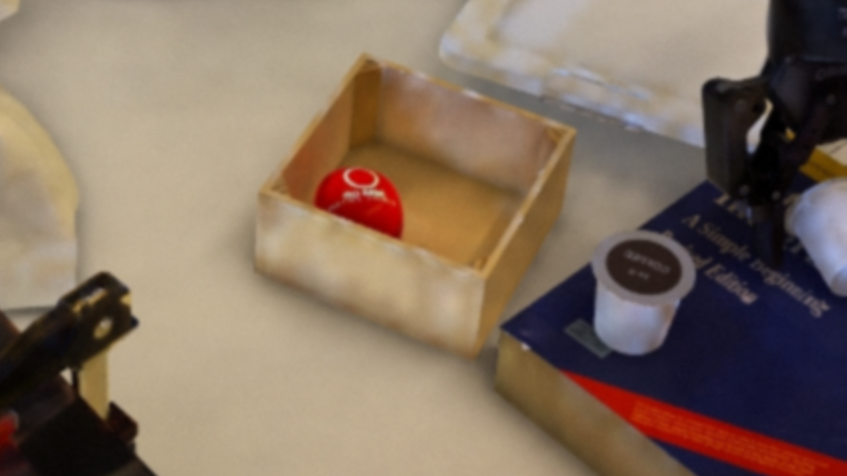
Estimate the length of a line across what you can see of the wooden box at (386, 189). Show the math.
Actual span ≈ 14.9 cm
Edge pixels: (290, 150), (538, 251)
Span in the image = √((538 - 290)² + (251 - 150)²) = 268 px
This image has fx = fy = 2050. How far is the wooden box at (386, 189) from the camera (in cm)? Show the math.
Depth = focal length · actual span / span in the image = 2050 · 14.9 / 268 = 114.0 cm
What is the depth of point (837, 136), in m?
1.055
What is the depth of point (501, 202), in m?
1.178
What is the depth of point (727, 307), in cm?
107.0
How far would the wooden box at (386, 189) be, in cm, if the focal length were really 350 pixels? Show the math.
Depth = focal length · actual span / span in the image = 350 · 14.9 / 268 = 19.5 cm
